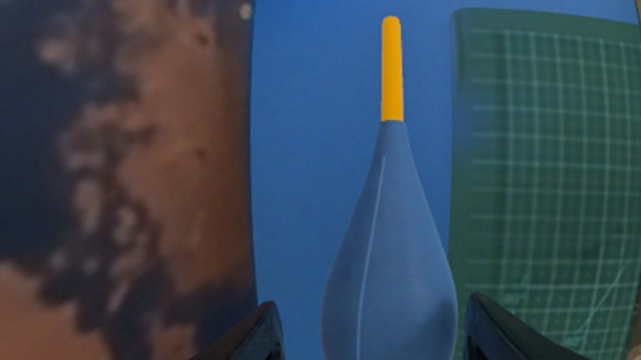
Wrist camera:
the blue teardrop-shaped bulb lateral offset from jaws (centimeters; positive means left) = -0.3
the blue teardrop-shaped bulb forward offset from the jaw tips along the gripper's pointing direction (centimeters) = 0.9
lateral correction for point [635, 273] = right
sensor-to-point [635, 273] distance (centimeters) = 11.0
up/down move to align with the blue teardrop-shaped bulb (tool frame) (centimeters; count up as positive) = +1.2
